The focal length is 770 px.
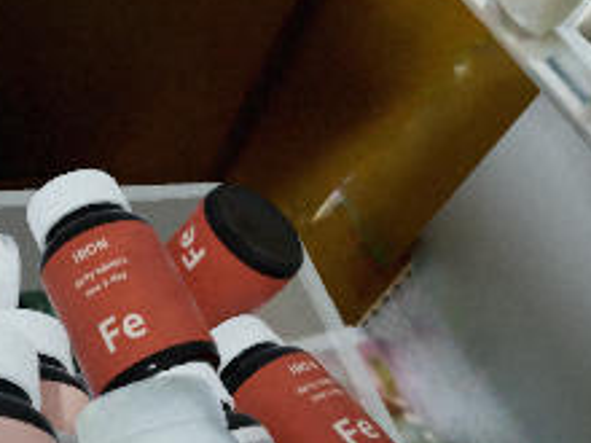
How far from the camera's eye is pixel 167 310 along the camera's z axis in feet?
1.05

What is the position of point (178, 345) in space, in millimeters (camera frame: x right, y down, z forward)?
(-49, 52, 312)

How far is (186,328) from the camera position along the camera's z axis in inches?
12.58

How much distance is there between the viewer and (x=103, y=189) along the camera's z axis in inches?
14.09

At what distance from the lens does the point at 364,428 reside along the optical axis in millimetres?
324

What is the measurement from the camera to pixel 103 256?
1.075ft

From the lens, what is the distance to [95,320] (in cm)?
31.6

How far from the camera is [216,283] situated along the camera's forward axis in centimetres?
36.1

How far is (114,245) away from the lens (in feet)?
1.09

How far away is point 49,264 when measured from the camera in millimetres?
335
